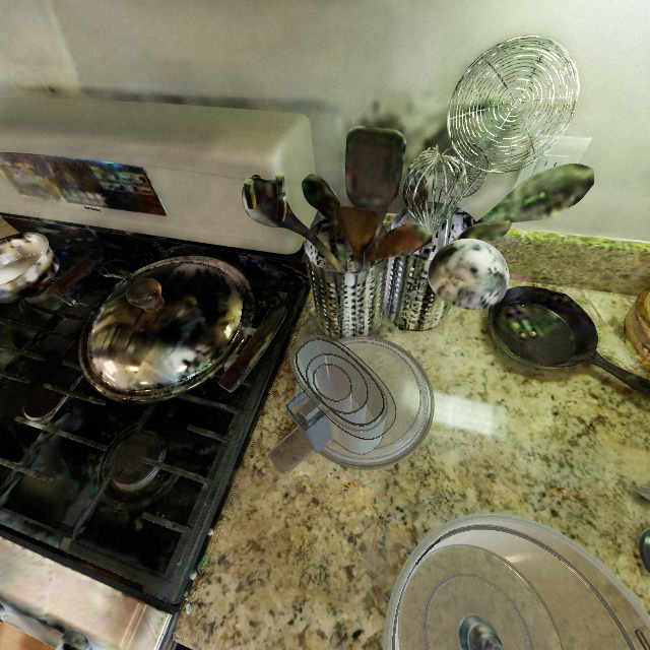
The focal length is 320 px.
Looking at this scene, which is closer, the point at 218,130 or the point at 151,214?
the point at 218,130

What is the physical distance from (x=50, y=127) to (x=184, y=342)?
15.28 inches

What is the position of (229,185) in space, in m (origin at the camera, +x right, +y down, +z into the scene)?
(-0.136, -0.198, 0.453)

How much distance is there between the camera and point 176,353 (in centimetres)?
44.1

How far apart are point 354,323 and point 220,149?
0.306 metres

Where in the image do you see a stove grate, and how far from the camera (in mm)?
(175, 588), 375 mm

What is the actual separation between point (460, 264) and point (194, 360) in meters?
0.359

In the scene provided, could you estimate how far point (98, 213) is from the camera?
22.91 inches

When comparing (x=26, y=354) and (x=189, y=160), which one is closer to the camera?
(x=189, y=160)

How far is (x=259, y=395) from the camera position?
50.4 cm

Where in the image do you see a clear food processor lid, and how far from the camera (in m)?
(366, 419), 0.340 m

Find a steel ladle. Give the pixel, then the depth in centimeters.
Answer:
(460,268), 32.9 centimeters

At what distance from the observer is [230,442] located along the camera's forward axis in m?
0.465

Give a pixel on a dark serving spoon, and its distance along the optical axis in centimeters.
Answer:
(321, 194), 41.8 centimeters

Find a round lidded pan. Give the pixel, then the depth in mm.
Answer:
[176,346], 444 mm

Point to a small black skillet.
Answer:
(517,324)

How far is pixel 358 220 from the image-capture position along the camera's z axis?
413 mm

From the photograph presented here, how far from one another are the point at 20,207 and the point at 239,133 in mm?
530

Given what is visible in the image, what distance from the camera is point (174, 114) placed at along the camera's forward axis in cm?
47.8

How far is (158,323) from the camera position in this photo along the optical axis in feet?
1.503

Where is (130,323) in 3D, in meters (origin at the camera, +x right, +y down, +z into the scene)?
(-0.281, -0.002, 0.463)

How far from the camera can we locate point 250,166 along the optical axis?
16.46 inches
